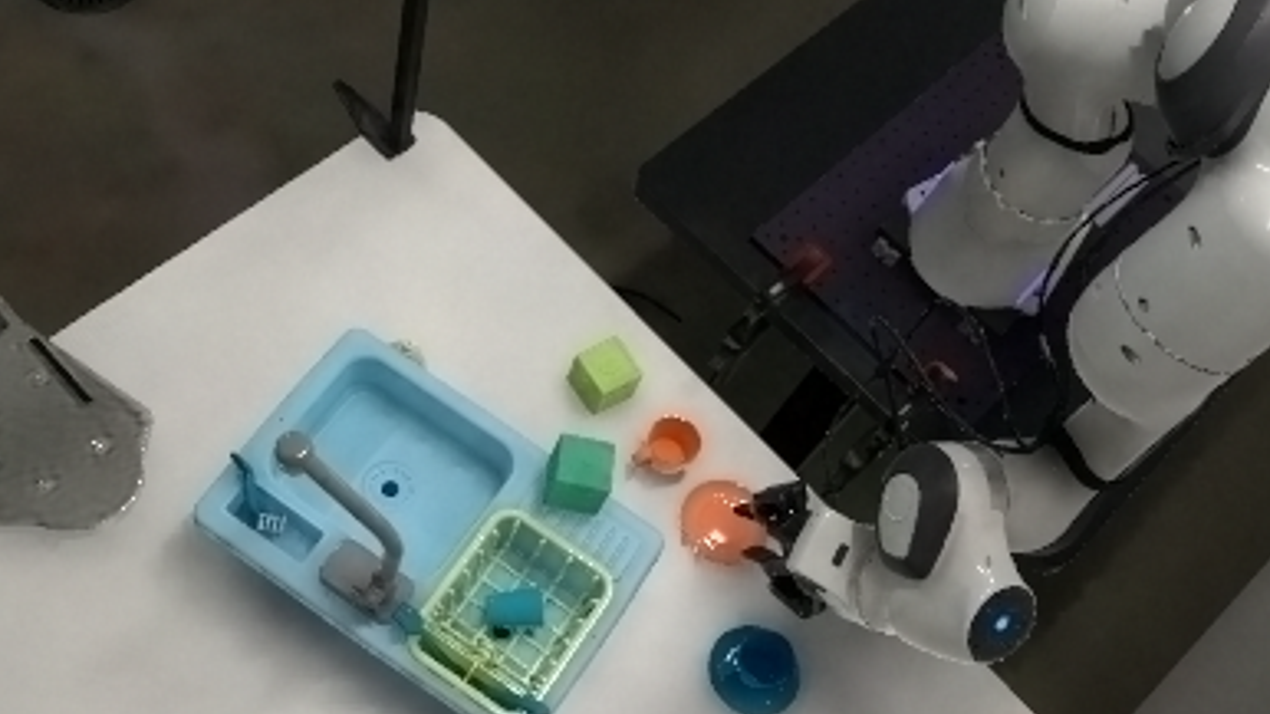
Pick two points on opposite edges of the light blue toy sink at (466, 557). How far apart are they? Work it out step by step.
Physical size ≈ 38.9 cm
Edge pixels: (269, 418), (598, 650)
Size in the image = √((598 − 269)² + (650 − 418)²) = 403 px
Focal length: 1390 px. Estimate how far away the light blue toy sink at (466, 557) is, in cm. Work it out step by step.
Depth = focal length × physical size ÷ size in the image = 1390 × 38.9 ÷ 403 = 134.2 cm
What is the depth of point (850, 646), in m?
1.458
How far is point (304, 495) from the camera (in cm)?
139.0
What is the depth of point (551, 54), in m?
2.532
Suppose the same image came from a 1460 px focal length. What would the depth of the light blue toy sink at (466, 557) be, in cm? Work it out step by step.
Depth = focal length × physical size ÷ size in the image = 1460 × 38.9 ÷ 403 = 140.9 cm
